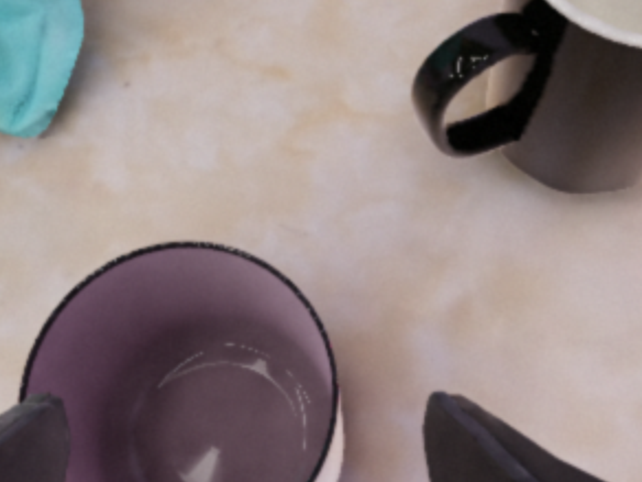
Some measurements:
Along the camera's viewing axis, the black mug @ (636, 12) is 0.331 m out.
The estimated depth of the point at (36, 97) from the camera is 0.342 m.
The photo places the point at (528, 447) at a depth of 0.111 m.
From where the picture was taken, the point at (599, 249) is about 0.325 m away.
